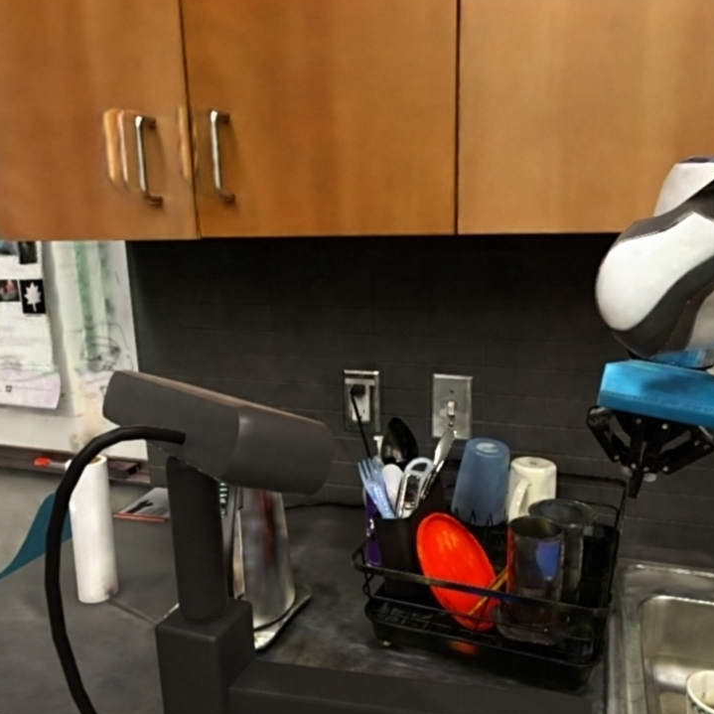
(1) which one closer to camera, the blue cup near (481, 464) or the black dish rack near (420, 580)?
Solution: The black dish rack
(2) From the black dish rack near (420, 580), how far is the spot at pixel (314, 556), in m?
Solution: 0.350 m
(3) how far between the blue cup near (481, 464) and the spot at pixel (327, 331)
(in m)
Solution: 0.364 m
